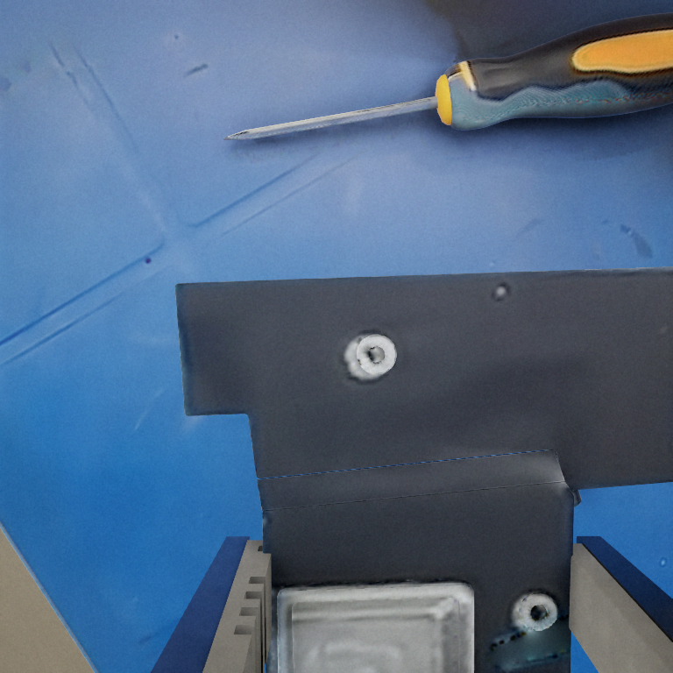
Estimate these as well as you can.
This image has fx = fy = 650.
Q: How far away from the viewer does point (208, 421) sit?
(A) 15.2 centimeters (B) 23.3 centimeters (C) 35.6 centimeters (D) 54.6 centimeters
A: (B) 23.3 centimeters
Q: what is distance of point (478, 402) to the camera
(A) 4.4 centimeters (B) 2.1 centimeters (C) 9.3 centimeters (D) 1.0 centimeters
A: (C) 9.3 centimeters
Q: Measured from the camera, is point (342, 563) farther than point (168, 628)?
(A) No (B) Yes
A: (A) No
Q: Straight-line distance, point (576, 59) to point (208, 421)?
(A) 16.7 centimeters (B) 11.3 centimeters (C) 7.7 centimeters (D) 24.6 centimeters
A: (A) 16.7 centimeters
Q: Compute the depth of point (596, 380) in camera coordinates.
(A) 9.3 centimeters (B) 2.3 centimeters (C) 4.6 centimeters
A: (A) 9.3 centimeters
Q: Depth-wise, which is further back, point (576, 59) or point (575, 475)?
(A) point (575, 475) (B) point (576, 59)
A: (B) point (576, 59)
